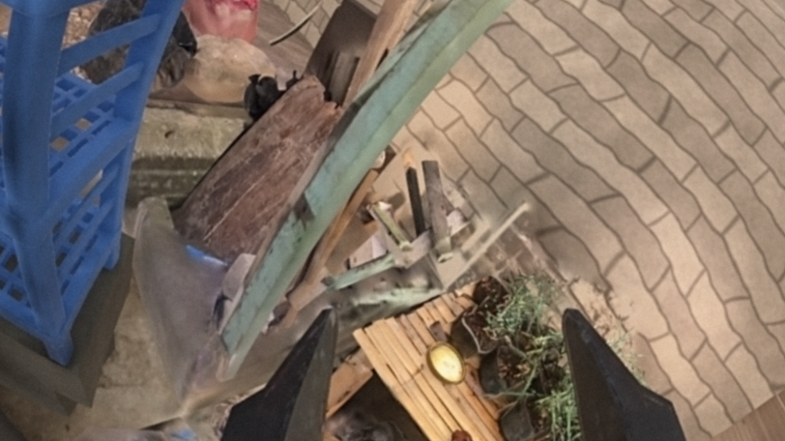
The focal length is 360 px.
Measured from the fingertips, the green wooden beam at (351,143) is 0.25 meters away.
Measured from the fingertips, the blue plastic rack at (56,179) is 0.26 meters away.
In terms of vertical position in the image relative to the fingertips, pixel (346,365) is further down.
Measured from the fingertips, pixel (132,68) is 0.27 meters away.
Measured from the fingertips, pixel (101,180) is 0.31 meters away.
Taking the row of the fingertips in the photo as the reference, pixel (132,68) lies above it.
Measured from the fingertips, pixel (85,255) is 0.38 meters away.
